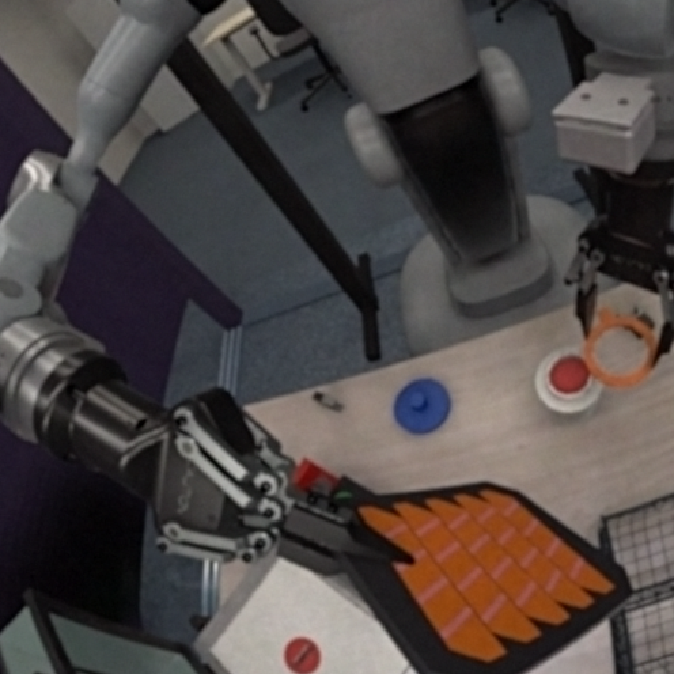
Not the pixel distance, the real one: how far is the ring located at x=602, y=375 from the blue lid located at x=411, y=409? (Unit: millimeters)
roughly 237 millimeters
Not the pixel distance, the real one: how far is the salmon located at x=464, y=605 from pixel x=46, y=402? (Unit: millimeters)
roughly 215 millimeters
Not the pixel distance, the real one: how far is pixel x=353, y=23 from pixel x=108, y=133? (Unit: millimeters)
roughly 344 millimeters
